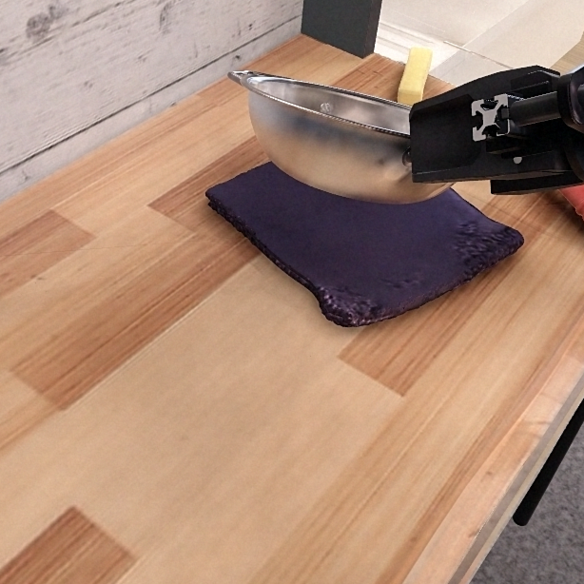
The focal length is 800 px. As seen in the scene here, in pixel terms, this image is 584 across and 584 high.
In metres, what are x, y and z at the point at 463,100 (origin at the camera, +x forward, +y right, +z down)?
(0.228, 0.049, -0.055)

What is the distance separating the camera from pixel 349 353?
315 millimetres

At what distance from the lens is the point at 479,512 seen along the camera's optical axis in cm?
26.8

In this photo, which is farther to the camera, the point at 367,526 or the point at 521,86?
the point at 367,526

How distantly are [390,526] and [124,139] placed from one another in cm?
24.3

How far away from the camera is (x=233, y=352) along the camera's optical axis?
1.018 ft

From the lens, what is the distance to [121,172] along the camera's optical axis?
387 millimetres

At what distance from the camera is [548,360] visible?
32.0 cm

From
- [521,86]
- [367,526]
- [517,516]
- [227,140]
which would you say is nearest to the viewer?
[521,86]

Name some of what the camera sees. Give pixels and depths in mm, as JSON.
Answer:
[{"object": "silver vessel", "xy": [304, 122], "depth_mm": 257}]

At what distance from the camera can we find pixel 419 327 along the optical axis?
0.328 m

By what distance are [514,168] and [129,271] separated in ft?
0.594

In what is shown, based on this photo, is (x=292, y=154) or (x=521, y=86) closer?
(x=521, y=86)

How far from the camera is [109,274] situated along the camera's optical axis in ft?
1.103

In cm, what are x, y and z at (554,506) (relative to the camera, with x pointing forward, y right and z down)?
(96.7, 31.7, 26.0)

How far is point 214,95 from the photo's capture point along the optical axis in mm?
444

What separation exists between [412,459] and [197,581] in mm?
86

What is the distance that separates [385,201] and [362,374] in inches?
2.77
